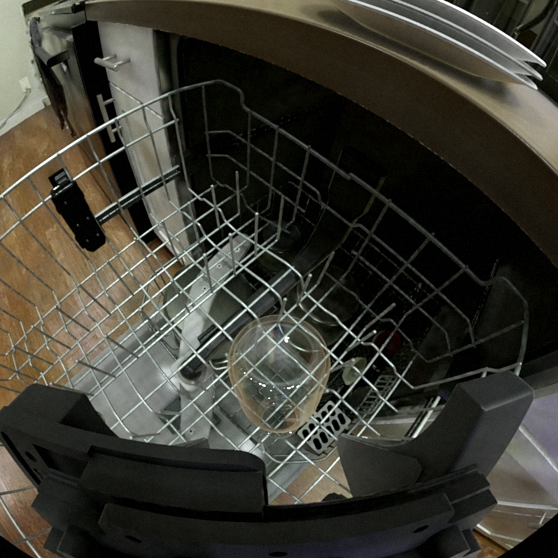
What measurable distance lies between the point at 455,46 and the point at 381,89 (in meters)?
0.055

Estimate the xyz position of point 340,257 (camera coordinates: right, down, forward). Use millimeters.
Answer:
(216, -74, 986)

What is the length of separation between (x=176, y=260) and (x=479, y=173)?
0.381 m

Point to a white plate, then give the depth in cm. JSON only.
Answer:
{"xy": [367, 15], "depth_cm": 11.6}

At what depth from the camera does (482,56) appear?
0.093 m

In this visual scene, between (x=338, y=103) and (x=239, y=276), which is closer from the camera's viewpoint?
(x=239, y=276)

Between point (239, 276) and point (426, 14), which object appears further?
point (239, 276)

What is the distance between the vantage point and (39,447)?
35mm

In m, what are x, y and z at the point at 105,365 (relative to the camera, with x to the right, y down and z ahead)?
(-0.462, 0.232, 0.641)

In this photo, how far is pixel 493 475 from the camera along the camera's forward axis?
1.075 feet

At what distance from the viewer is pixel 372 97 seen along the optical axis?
5.52 inches

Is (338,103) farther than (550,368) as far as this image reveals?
Yes

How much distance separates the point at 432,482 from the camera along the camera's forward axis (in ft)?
0.116

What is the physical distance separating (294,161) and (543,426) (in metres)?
0.788

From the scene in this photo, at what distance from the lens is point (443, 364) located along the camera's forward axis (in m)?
0.337

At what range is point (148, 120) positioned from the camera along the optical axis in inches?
17.26

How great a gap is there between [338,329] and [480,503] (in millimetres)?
569

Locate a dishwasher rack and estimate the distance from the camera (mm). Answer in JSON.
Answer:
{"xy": [346, 193], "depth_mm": 335}

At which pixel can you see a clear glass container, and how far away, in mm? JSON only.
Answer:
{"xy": [268, 358], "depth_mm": 196}

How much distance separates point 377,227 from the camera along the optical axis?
37.16 inches
